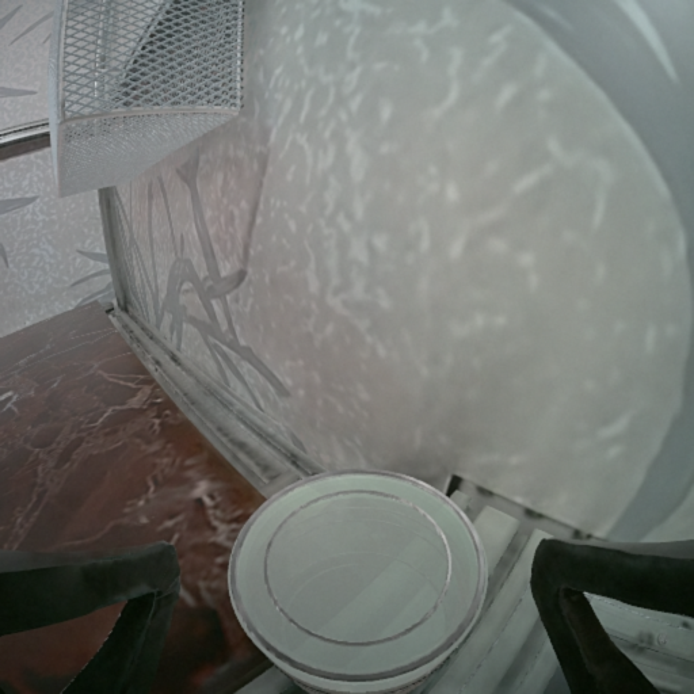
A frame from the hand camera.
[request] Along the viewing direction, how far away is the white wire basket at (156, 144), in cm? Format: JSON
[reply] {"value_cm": 18.7}
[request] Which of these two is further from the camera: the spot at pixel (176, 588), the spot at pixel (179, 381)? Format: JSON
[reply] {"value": "spot at pixel (179, 381)"}
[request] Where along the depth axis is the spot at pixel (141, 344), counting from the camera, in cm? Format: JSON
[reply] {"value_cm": 45.1}
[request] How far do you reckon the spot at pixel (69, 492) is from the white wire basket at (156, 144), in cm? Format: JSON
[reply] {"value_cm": 24.1}
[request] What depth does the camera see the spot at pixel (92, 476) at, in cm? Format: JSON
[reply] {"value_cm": 17.1}
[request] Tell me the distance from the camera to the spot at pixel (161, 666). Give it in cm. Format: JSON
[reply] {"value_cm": 7.9}
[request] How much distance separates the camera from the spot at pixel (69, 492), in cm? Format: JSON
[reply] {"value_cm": 15.5}
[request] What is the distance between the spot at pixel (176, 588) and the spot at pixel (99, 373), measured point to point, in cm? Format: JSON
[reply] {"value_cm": 31.9}
